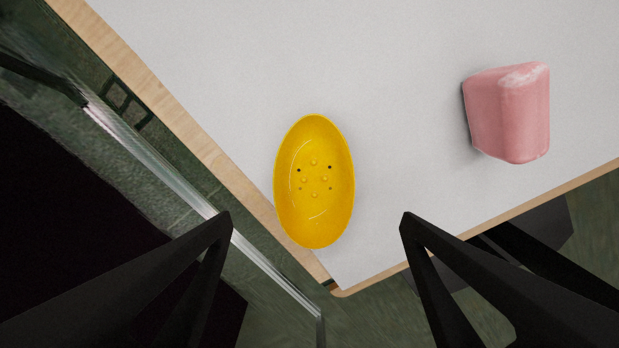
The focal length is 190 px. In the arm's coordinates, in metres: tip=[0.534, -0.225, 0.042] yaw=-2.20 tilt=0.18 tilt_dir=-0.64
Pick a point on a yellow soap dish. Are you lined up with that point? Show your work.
Yellow soap dish: at (320, 200)
Spot straight below the gripper: (313, 167)
Gap right in the picture ≈ 0.008 m
Gap up in the picture ≈ -0.038 m
Picture right, in the arm's axes = (cos(yaw), sin(yaw)) = (cos(-2.20), sin(-2.20)) = (-0.589, -0.808)
Picture up, in the arm's axes = (-sin(yaw), cos(yaw)) = (0.808, -0.589)
Move = gap right * picture right + gap up * picture up = 0.008 * (-0.589, -0.808) + (-0.038) * (0.808, -0.589) = (-0.035, 0.016) m
New position = tip + move = (0.534, -0.225) + (-0.035, 0.016) = (0.499, -0.209) m
Length of the move = sqrt((-0.035)^2 + 0.016^2) = 0.038 m
Lined up (within 0.02 m)? 0.038 >= 0.02, so no
